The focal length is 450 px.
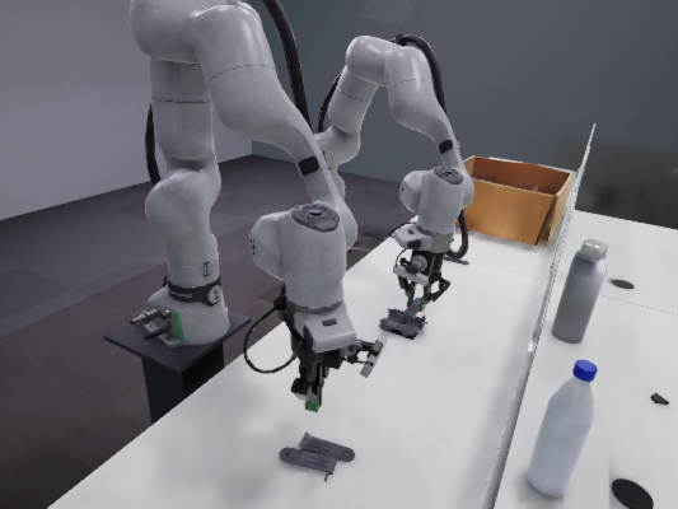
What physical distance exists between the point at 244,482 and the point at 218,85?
2.044 feet

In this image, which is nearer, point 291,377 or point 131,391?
point 291,377

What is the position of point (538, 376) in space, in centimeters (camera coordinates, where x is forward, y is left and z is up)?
(101.6, -45.2, -27.5)

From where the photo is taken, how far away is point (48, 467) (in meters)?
1.56

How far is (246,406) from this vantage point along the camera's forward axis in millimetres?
886

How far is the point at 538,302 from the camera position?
132.2cm

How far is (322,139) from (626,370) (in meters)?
1.00

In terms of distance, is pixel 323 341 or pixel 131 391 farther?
pixel 131 391

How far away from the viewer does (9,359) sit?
2.06 metres

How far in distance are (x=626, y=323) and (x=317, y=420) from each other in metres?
0.93

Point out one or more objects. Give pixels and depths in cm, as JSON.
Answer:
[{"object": "blue capped bottle", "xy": [573, 423], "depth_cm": 67.2}, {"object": "divider", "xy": [494, 493], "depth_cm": 38.9}, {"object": "brown cardboard box", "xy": [517, 214], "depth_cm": 167.8}, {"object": "silver capped flask", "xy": [566, 326], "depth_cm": 112.5}]

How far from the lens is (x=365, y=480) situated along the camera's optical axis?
29.49 inches

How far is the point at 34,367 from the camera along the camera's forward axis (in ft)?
6.62

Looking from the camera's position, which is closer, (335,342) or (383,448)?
(335,342)

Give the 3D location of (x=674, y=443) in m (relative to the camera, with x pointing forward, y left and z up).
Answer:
(0.855, -0.643, -0.362)

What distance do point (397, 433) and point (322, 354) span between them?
0.28m

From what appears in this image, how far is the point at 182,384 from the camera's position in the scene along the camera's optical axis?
1.05 meters

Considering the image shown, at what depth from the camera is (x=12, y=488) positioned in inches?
58.56
